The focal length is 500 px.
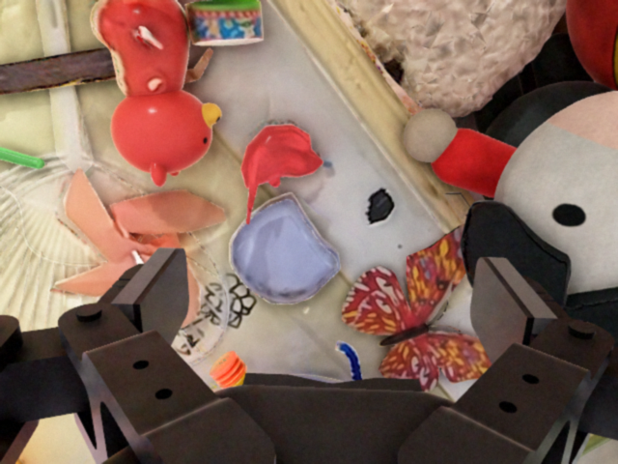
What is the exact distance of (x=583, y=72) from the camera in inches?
17.18

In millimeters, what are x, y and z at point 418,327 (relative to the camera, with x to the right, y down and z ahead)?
(96, 83, 433)

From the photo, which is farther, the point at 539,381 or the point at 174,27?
the point at 174,27

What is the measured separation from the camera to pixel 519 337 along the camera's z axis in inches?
4.41

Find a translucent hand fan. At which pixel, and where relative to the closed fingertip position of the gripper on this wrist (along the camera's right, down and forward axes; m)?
[65, 142], offset (-0.193, -0.081, 0.226)

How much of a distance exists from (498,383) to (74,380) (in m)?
0.081

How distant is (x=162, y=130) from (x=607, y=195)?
27.2cm

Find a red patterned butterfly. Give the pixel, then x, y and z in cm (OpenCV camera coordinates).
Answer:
[431,282], at (10.4, 4.3, 42.4)

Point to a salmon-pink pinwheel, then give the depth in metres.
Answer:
(81, 193), 0.379 metres

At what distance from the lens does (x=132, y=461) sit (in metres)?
0.068

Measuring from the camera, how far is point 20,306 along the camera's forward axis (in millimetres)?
427

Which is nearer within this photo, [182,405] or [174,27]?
[182,405]

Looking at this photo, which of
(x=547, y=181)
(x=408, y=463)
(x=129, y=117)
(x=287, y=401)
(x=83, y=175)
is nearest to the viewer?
(x=408, y=463)

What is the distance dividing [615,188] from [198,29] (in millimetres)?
267

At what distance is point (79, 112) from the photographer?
1.224 ft

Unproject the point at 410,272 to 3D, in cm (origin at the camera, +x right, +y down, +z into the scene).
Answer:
(8.7, 3.4, 42.1)

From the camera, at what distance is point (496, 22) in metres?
0.327

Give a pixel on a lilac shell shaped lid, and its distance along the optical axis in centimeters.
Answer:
(296, 265), 41.9 centimeters

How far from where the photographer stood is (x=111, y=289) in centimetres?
12.5

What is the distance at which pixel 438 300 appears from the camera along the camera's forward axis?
1.403ft

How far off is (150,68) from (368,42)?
161 mm
